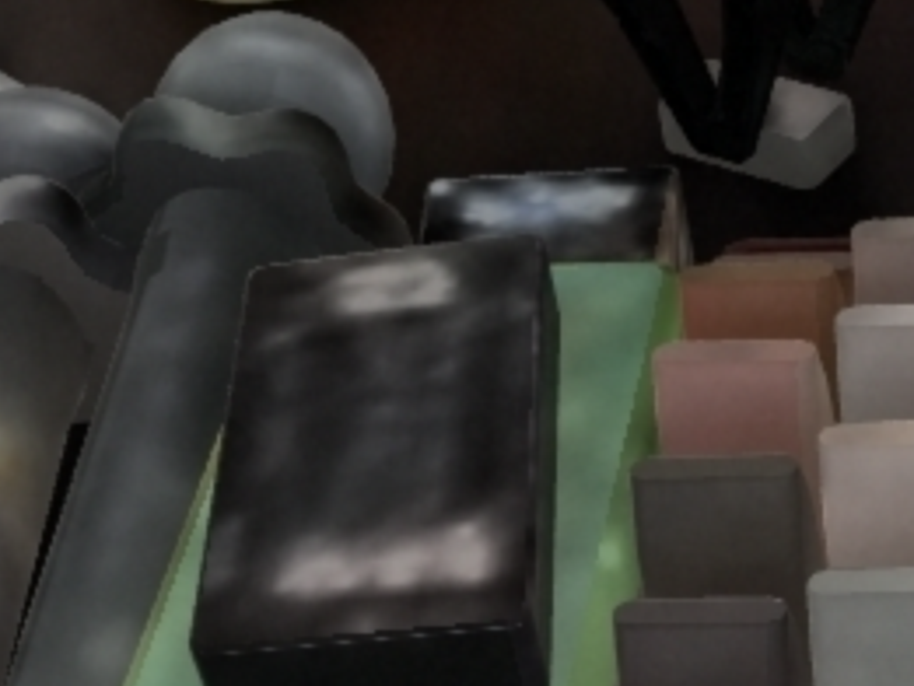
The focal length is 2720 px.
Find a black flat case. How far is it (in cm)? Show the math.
Location: (449, 488)
Edge pixels: (214, 478), (556, 487)
Size in the image = sqrt((556 - 214)^2 + (487 - 478)^2) = 342 px
Physical size: about 6.0 cm
Distance from the camera = focal length * physical size / size in the image = 2720 * 6.0 / 342 = 47.7 cm
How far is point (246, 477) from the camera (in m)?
0.473
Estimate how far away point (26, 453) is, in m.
0.532
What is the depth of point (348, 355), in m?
0.492
